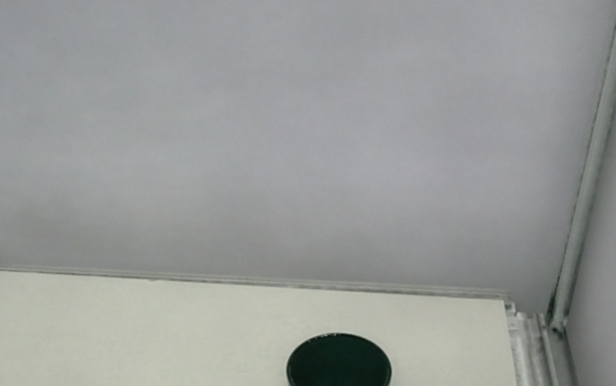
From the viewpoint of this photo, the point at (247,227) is 90.7 cm away.
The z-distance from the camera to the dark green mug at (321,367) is 70.0 cm.
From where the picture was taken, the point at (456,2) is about 74.3 cm away.
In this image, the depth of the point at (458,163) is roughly 83.3 cm.
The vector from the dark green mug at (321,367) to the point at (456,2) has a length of 36.6 cm.
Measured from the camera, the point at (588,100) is 78.0 cm away.
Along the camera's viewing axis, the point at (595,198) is 80.3 cm out.
